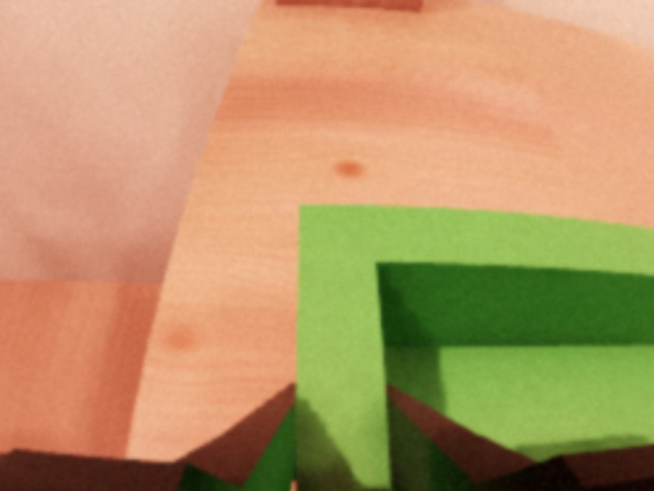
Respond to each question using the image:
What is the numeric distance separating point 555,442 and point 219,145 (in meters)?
0.23

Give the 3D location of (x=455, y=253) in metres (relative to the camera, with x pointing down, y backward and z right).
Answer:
(0.002, -0.135, 0.038)

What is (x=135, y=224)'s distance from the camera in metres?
0.75

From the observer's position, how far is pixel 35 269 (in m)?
0.86

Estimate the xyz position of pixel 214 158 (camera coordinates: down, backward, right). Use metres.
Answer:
(-0.049, -0.252, -0.062)

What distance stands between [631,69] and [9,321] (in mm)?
775

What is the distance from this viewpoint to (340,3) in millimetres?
374

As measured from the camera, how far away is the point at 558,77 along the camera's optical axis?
327mm

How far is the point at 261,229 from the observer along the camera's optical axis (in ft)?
0.73

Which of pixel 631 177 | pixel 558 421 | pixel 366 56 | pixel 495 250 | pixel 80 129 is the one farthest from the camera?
pixel 80 129

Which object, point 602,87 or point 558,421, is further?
point 602,87

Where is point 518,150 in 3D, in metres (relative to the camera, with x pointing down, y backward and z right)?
(-0.061, -0.265, 0.115)

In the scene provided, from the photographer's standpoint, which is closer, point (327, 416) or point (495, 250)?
point (327, 416)

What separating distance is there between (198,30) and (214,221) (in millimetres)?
346

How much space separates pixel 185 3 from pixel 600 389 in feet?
1.63

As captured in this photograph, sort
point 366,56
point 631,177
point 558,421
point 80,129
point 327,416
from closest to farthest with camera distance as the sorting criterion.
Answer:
point 327,416 < point 558,421 < point 631,177 < point 366,56 < point 80,129

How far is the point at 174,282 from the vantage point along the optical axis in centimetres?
20.3

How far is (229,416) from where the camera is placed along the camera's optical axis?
0.17 m

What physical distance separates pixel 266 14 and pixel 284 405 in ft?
1.18

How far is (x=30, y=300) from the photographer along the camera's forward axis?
543 millimetres

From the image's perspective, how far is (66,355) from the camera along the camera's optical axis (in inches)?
19.50

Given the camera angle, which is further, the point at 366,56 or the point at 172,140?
the point at 172,140

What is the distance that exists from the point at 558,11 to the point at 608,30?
0.06m
